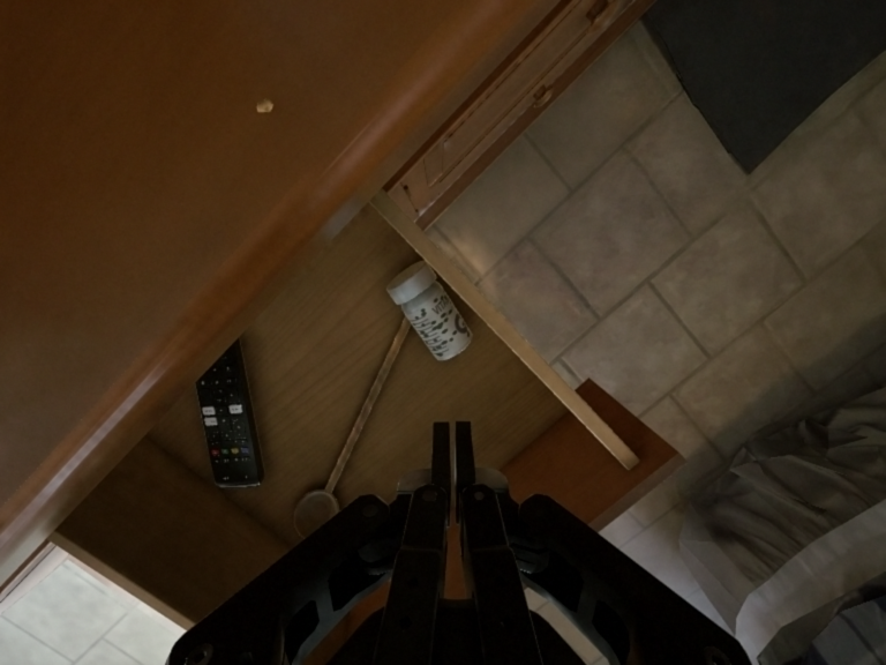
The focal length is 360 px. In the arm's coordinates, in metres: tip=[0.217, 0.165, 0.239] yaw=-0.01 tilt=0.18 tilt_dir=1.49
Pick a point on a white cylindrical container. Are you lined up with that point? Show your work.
White cylindrical container: at (441, 341)
Where the gripper would land: (445, 352)
Error right in the image ≈ -0.003 m
Error up in the image ≈ 0.010 m
Image right, in the arm's axes = (cos(yaw), sin(yaw)) = (cos(-0.01), sin(-0.01)) = (1.000, -0.010)
Image up, in the arm's axes = (-sin(yaw), cos(yaw)) = (0.010, 1.000)
Move = error right × image right + error up × image up = -0.003 × (1.000, -0.010) + 0.010 × (0.010, 1.000) = (-0.003, 0.010) m
Goal = tip + move = (0.217, 0.165) + (-0.003, 0.010) = (0.214, 0.175) m
Distance to move = √((-0.003)² + 0.010²) = 0.010 m
Lined up (within 0.02 m)? 0.010 < 0.02, so yes
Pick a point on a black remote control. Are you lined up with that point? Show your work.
Black remote control: at (223, 381)
Where the gripper would land: (445, 352)
Error right in the image ≈ -0.200 m
Error up in the image ≈ -0.031 m
Image right, in the arm's axes = (cos(yaw), sin(yaw)) = (cos(-0.01), sin(-0.01)) = (1.000, -0.010)
Image up, in the arm's axes = (-sin(yaw), cos(yaw)) = (0.010, 1.000)
Move = error right × image right + error up × image up = -0.200 × (1.000, -0.010) + (-0.031) × (0.010, 1.000) = (-0.200, -0.029) m
Goal = tip + move = (0.217, 0.165) + (-0.200, -0.029) = (0.017, 0.136) m
Distance to move = √((-0.200)² + (-0.029)²) = 0.202 m
Lined up (within 0.02 m)? 0.202 ≥ 0.02, so no
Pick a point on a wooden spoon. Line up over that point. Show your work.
Wooden spoon: at (313, 502)
Where the gripper would land: (445, 352)
Error right in the image ≈ -0.135 m
Error up in the image ≈ -0.171 m
Image right, in the arm's axes = (cos(yaw), sin(yaw)) = (cos(-0.01), sin(-0.01)) = (1.000, -0.010)
Image up, in the arm's axes = (-sin(yaw), cos(yaw)) = (0.010, 1.000)
Move = error right × image right + error up × image up = -0.135 × (1.000, -0.010) + (-0.171) × (0.010, 1.000) = (-0.137, -0.170) m
Goal = tip + move = (0.217, 0.165) + (-0.137, -0.170) = (0.080, -0.005) m
Distance to move = √((-0.137)² + (-0.170)²) = 0.218 m
Lined up before the move (within 0.02 m)? 0.218 ≥ 0.02, so no
